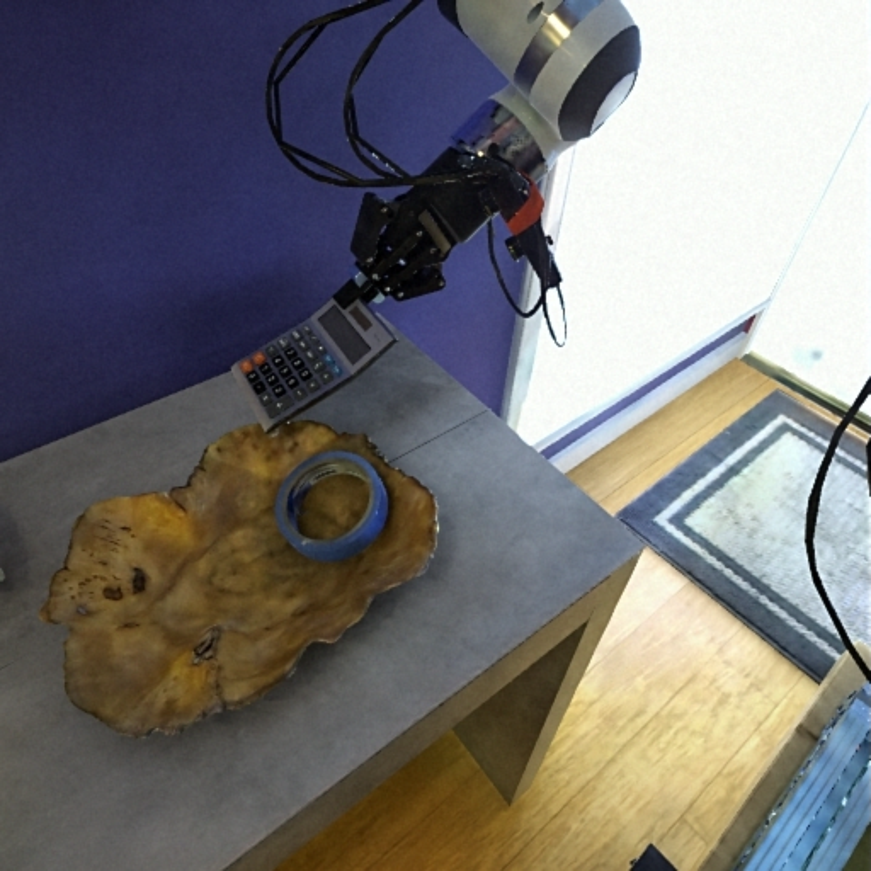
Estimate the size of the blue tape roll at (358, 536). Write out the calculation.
Actual size ≈ 9.5 cm
Edge pixels: (292, 545), (372, 466)
Size in pixels = sqrt((372 - 292)^2 + (545 - 466)^2) = 112 px
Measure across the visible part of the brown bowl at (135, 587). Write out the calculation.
Actual size ≈ 29.5 cm
Edge pixels: (66, 659), (414, 476)
Size in pixels = sqrt((414 - 66)^2 + (659 - 476)^2) = 393 px
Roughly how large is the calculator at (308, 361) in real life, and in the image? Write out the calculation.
Actual size ≈ 14.3 cm
Edge pixels: (248, 402), (377, 316)
Size in pixels = sqrt((377 - 248)^2 + (402 - 316)^2) = 155 px
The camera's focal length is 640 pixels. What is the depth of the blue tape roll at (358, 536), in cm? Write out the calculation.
Distance from the camera = focal length * actual size / size in pixels = 640 * 9.5 / 112 = 54.3 cm
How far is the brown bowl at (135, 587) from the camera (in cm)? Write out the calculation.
Distance from the camera = focal length * actual size / size in pixels = 640 * 29.5 / 393 = 48.0 cm
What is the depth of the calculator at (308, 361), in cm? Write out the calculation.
Distance from the camera = focal length * actual size / size in pixels = 640 * 14.3 / 155 = 59.0 cm
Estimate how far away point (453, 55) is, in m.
0.72
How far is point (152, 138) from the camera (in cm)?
57.2
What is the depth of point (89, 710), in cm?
42.0
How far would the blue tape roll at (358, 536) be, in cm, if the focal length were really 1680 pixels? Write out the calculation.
Distance from the camera = focal length * actual size / size in pixels = 1680 * 9.5 / 112 = 142.5 cm
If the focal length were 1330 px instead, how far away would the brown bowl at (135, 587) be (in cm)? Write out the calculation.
Distance from the camera = focal length * actual size / size in pixels = 1330 * 29.5 / 393 = 99.8 cm
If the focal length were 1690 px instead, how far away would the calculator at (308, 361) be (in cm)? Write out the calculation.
Distance from the camera = focal length * actual size / size in pixels = 1690 * 14.3 / 155 = 155.9 cm
